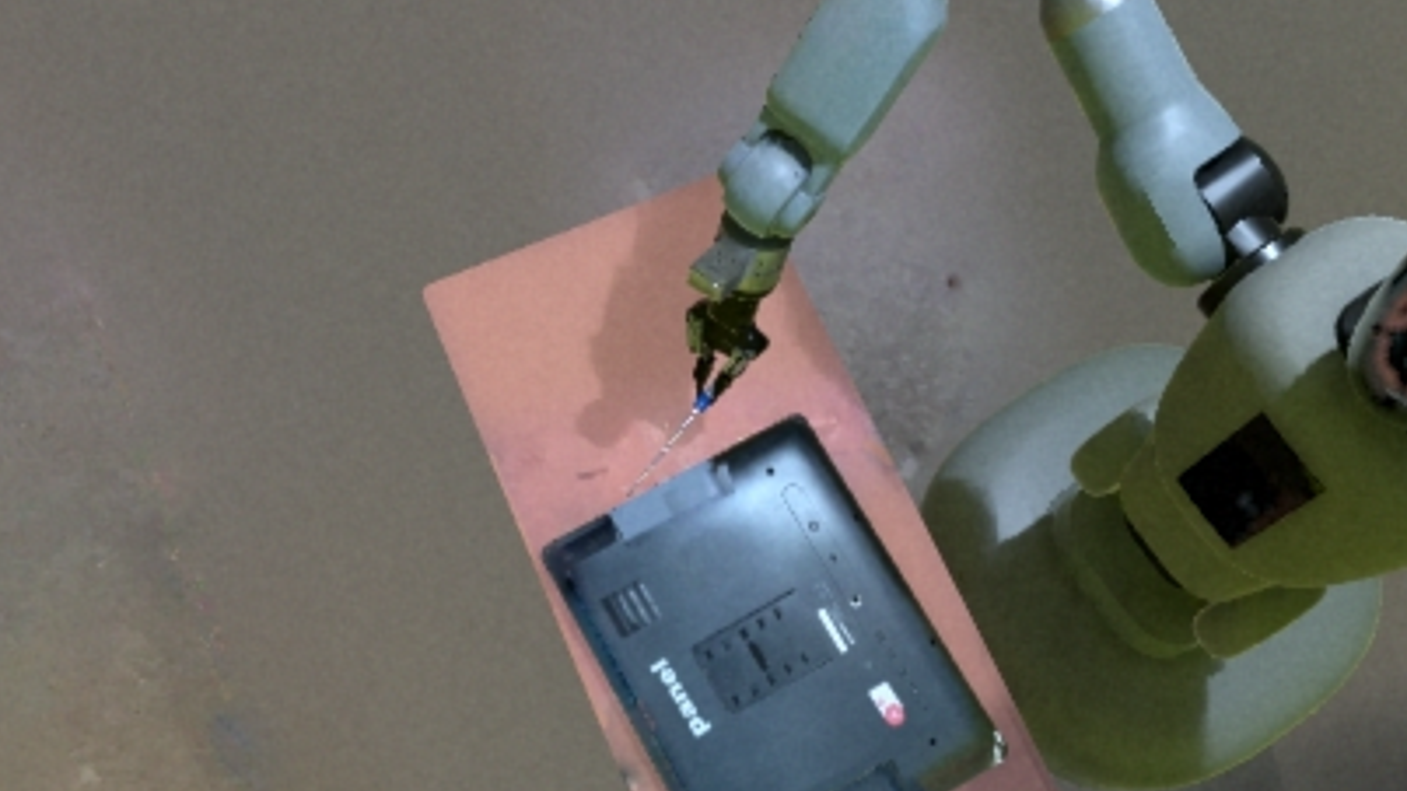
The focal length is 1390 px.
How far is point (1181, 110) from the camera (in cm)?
112.8
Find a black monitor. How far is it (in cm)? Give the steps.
Position in the image: (810, 722)
Edges: (637, 733), (906, 584)
Span in pixels = √((906 - 637)² + (733 - 584)²) = 308 px
Actual span ≈ 34.2 cm
Distance from the camera = focal length × actual span / span in pixels = 1390 × 34.2 / 308 = 154.3 cm
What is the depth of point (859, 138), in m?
1.254
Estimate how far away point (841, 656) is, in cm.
152.9
